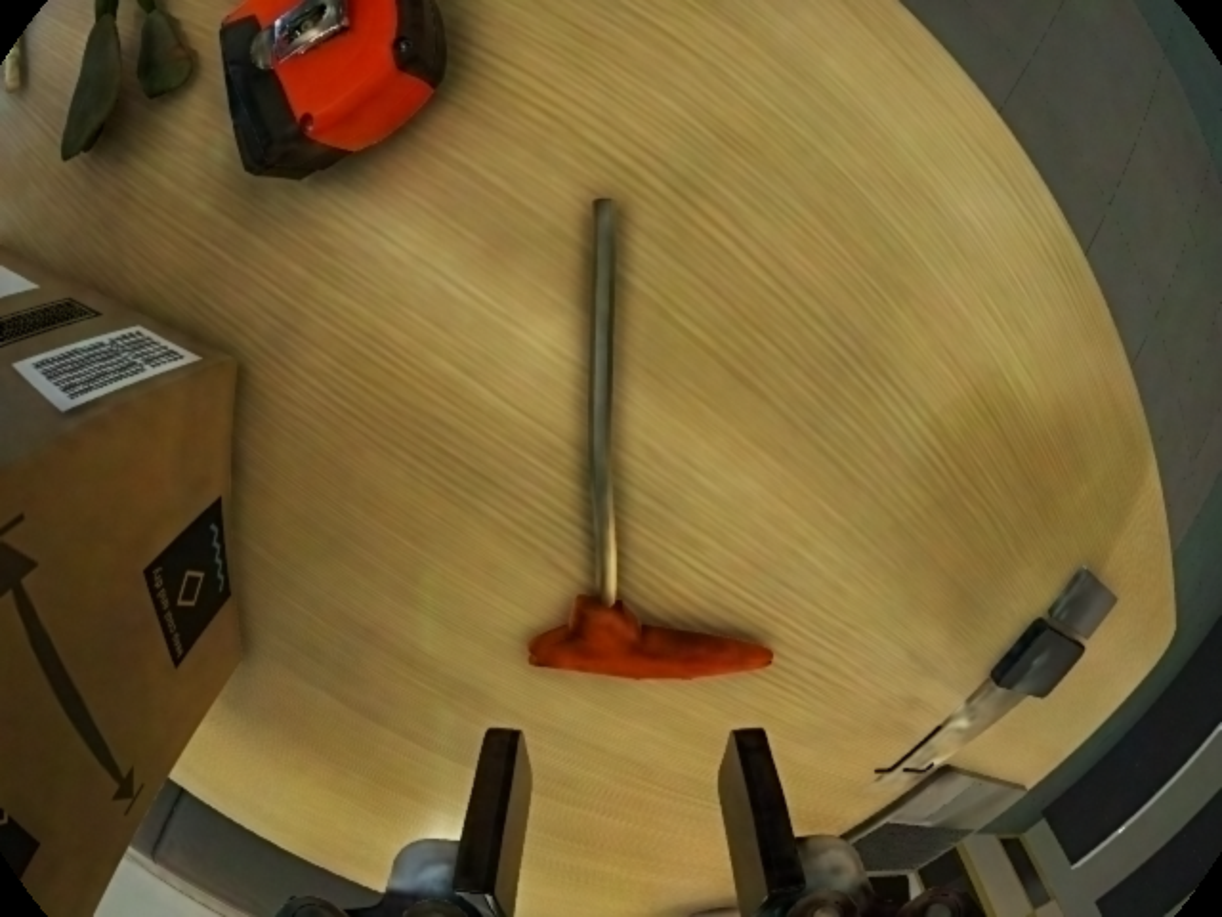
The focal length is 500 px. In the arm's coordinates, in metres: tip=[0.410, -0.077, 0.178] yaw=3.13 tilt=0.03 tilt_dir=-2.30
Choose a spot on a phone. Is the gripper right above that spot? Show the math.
Phone: at (1047, 658)
Spot straight below the gripper: (611, 499)
Error right in the image ~ 0.335 m
Error up in the image ~ -0.149 m
Image right, in the arm's axes = (cos(yaw), sin(yaw)) = (cos(3.13), sin(3.13)) = (-1.000, 0.012)
Image up, in the arm's axes = (-sin(yaw), cos(yaw)) = (-0.012, -1.000)
Move = error right * image right + error up * image up = 0.335 * (-1.000, 0.012) + (-0.149) * (-0.012, -1.000) = (-0.333, 0.153) m
New position = tip + move = (0.410, -0.077) + (-0.333, 0.153) = (0.077, 0.076) m
Length of the move = sqrt((-0.333)**2 + 0.153**2) = 0.366 m
Lined up (within 0.02 m)? 0.366 >= 0.02, so no
